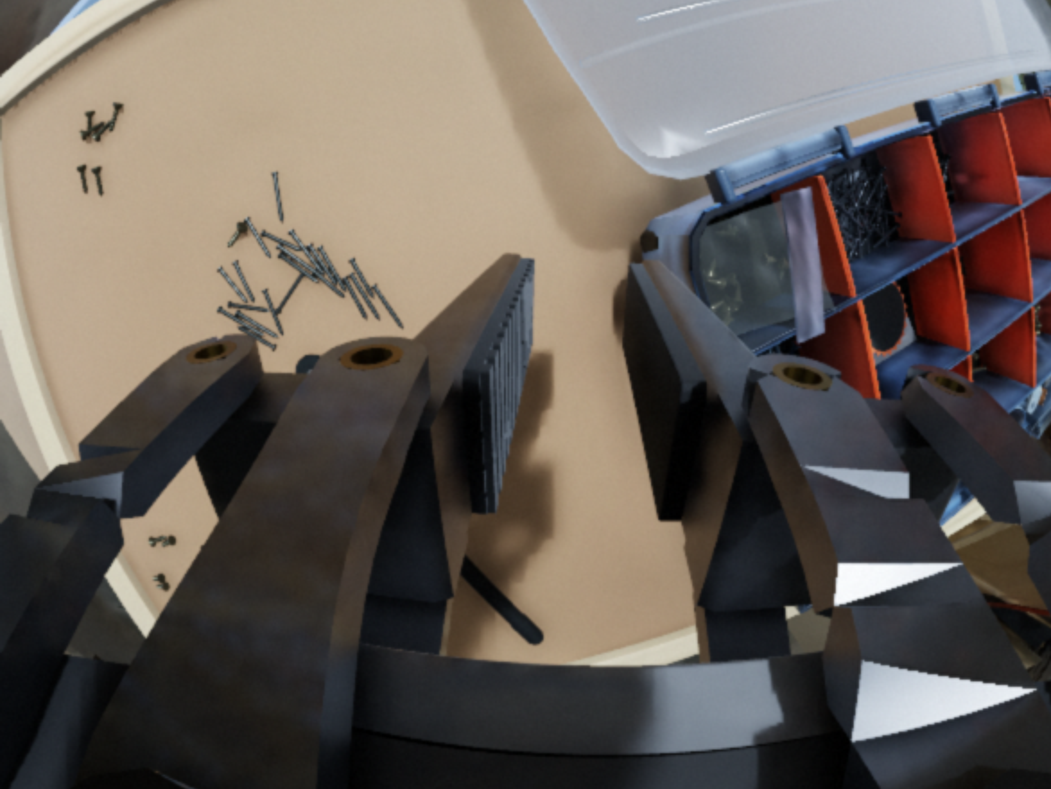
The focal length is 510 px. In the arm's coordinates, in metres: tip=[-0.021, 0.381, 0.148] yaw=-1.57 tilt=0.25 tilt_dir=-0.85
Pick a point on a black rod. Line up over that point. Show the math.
Black rod: at (537, 635)
Spot straight below the gripper: (537, 276)
Offset right in the picture ≈ 0.001 m
Offset up in the picture ≈ -0.170 m
Picture right, in the arm's axes = (cos(yaw), sin(yaw)) = (cos(-1.57), sin(-1.57)) = (0.001, -1.000)
Picture up, in the arm's axes = (-sin(yaw), cos(yaw)) = (1.000, 0.001)
Move = offset right × picture right + offset up × picture up = 0.001 × (0.001, -1.000) + (-0.170) × (1.000, 0.001) = (-0.170, -0.001) m
New position = tip + move = (-0.021, 0.381) + (-0.170, -0.001) = (-0.191, 0.380) m
Length of the move = √((-0.170)² + (-0.001)²) = 0.170 m
Lined up to begin with (within 0.02 m)? 0.170 ≥ 0.02, so no
